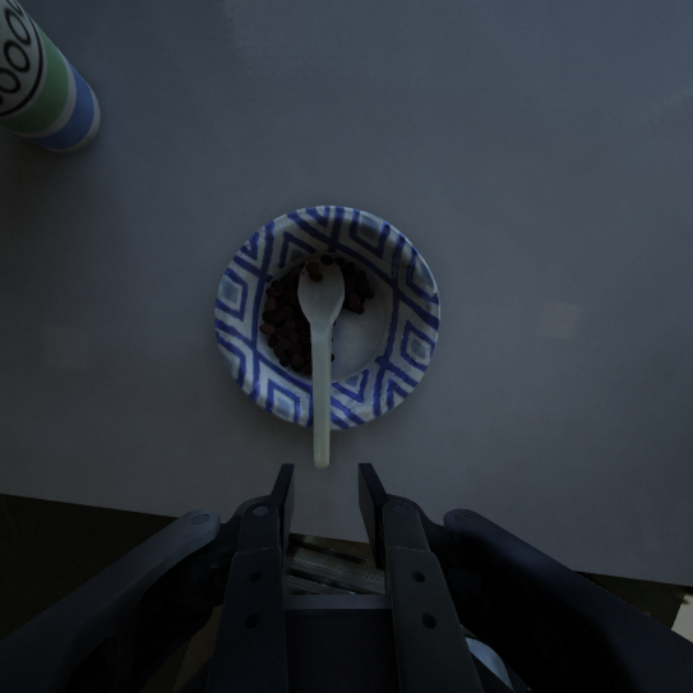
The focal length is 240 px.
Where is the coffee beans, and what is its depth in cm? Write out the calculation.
Pixel: (282, 338)
Edges: (264, 311), (290, 346)
Size in the image = √((290 − 264)² + (346 − 311)²) = 44 px
True size ≈ 3.4 cm
Depth = focal length × true size / size in the image = 240 × 3.4 / 44 = 18.5 cm
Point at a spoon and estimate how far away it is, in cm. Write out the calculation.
Pixel: (317, 309)
Edges: (320, 256), (320, 468)
Size in the image = 468 − 256 = 212 px
True size ≈ 15.1 cm
Depth = focal length × true size / size in the image = 240 × 15.1 / 212 = 17.1 cm
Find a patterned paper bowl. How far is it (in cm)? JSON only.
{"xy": [411, 322], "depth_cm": 17.1}
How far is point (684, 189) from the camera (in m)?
0.187
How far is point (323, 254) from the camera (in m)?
0.183
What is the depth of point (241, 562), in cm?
5.6
